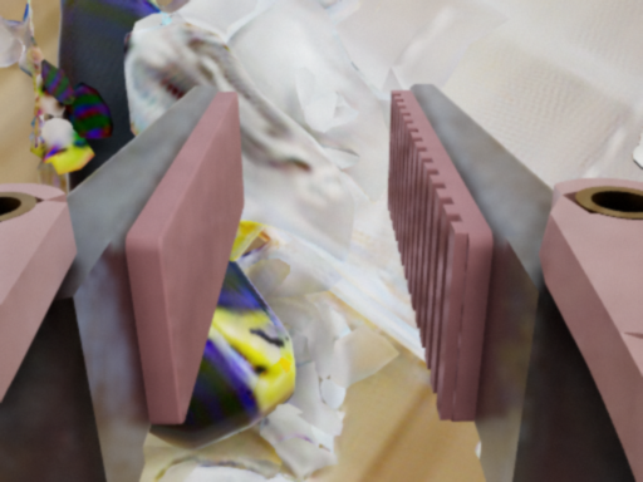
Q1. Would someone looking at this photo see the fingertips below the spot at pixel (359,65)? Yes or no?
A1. Yes.

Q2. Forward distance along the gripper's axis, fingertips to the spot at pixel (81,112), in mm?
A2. The spot at pixel (81,112) is 45 millimetres ahead.

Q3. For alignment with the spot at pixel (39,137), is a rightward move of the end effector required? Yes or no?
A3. No

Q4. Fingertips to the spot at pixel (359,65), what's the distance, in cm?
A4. Around 5.9 centimetres to the spot at pixel (359,65).

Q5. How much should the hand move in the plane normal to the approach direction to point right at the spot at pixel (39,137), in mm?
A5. It's 65 millimetres to the left and 12 millimetres down in the gripper's frame.

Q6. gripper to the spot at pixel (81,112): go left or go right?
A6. The answer is left.

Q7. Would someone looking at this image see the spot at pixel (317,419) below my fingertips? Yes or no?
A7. Yes.

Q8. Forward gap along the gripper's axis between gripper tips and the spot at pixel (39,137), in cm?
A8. About 5.1 centimetres along the axis.

